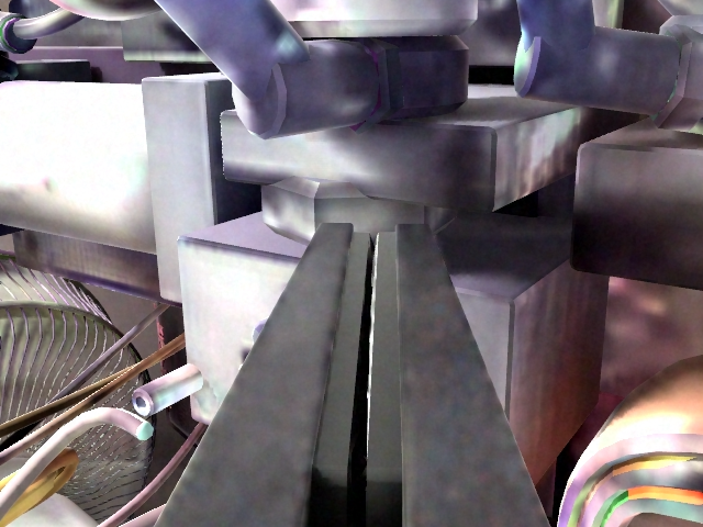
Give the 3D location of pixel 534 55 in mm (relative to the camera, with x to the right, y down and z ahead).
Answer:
(23, -26, 96)

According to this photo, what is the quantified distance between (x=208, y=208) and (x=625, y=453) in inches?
3.98

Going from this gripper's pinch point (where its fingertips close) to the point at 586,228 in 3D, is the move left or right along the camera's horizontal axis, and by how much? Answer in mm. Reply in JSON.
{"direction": "right", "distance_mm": 30}

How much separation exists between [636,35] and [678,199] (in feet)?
0.071

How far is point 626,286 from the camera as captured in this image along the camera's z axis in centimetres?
20.3

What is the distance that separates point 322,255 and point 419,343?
0.94 inches

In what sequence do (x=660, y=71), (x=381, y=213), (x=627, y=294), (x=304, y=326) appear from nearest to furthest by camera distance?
1. (x=304, y=326)
2. (x=660, y=71)
3. (x=381, y=213)
4. (x=627, y=294)

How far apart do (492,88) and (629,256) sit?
7.9 centimetres

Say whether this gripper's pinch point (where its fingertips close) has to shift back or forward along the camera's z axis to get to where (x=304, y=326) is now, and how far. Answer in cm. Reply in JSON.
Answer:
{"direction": "back", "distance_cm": 3.4}

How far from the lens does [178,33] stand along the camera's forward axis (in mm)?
225

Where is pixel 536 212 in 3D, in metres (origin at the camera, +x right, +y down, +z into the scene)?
(0.039, -0.011, 0.161)

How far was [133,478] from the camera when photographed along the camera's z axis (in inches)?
22.27

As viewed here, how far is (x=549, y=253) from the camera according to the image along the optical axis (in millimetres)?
136

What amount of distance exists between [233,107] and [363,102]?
0.214ft

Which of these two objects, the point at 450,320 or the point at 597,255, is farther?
the point at 597,255

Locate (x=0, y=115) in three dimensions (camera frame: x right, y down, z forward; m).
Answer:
(-0.100, -0.042, 0.218)

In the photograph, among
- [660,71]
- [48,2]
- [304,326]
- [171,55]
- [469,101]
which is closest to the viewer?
[304,326]

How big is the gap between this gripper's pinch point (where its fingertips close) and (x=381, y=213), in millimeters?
32

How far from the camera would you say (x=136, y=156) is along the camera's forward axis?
0.185 meters

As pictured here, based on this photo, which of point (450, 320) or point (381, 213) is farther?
point (381, 213)

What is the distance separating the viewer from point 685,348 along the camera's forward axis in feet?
0.650

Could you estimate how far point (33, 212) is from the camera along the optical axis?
0.216 m

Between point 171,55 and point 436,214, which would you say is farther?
point 171,55

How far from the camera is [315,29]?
111 mm

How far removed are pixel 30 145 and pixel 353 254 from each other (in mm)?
157

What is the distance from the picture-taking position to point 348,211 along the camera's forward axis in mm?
121

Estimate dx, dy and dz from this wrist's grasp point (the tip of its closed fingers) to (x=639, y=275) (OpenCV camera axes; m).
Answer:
(0.037, -0.005, 0.012)
